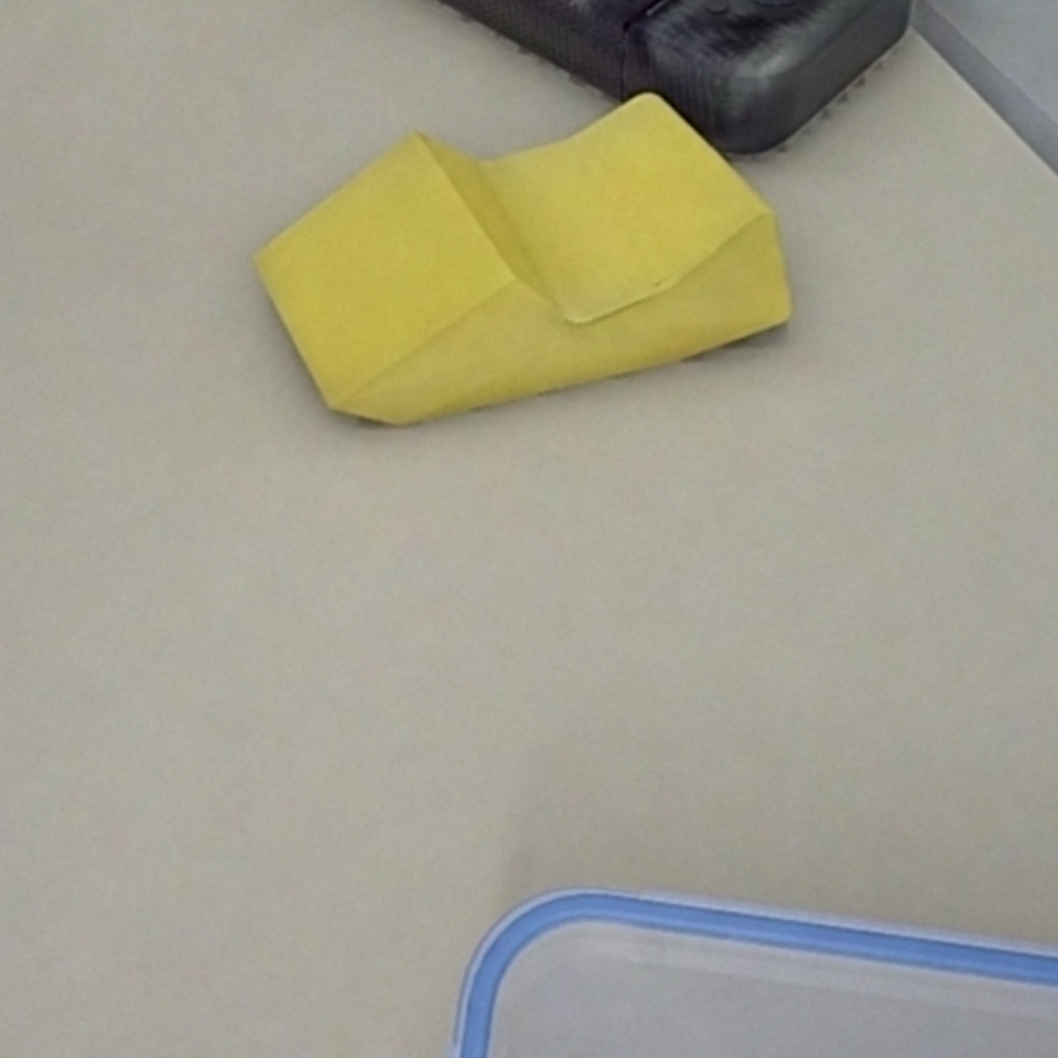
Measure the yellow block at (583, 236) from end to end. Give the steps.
Physical size ≈ 12.5 cm
Edge pixels: (278, 308), (760, 195)
Apparent size = √((760 - 278)² + (308 - 195)²) = 495 px
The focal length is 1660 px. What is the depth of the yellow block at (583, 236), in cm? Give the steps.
Distance = focal length · physical size / apparent size = 1660 · 12.5 / 495 = 41.9 cm
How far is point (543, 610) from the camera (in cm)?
38.5
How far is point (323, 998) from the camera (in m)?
0.330
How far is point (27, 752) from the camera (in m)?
0.370
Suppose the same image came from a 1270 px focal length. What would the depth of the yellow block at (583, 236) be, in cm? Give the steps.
Distance = focal length · physical size / apparent size = 1270 · 12.5 / 495 = 32.1 cm
